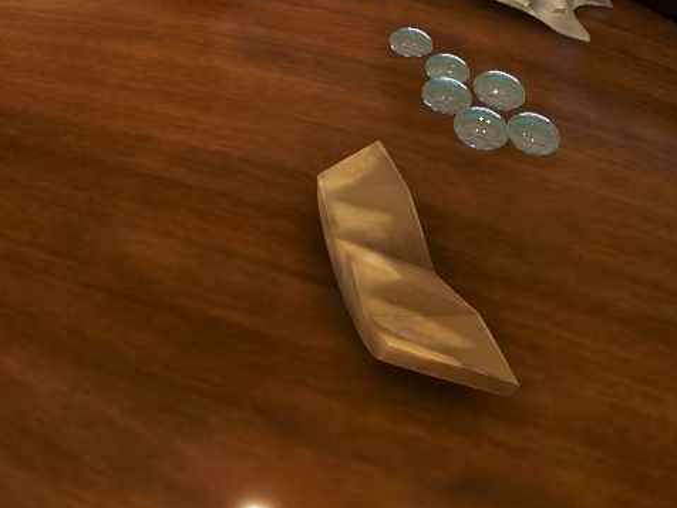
Input: Which object lies further away from the lens, the tan bent slab at (383,255) or the spot at pixel (270,162)?
Output: The spot at pixel (270,162)
Input: Is it the case that the spot at pixel (245,364) is closer to the camera than the spot at pixel (142,19)?
Output: Yes
Input: How far back from the lens is the spot at pixel (542,383)?
Output: 164 mm
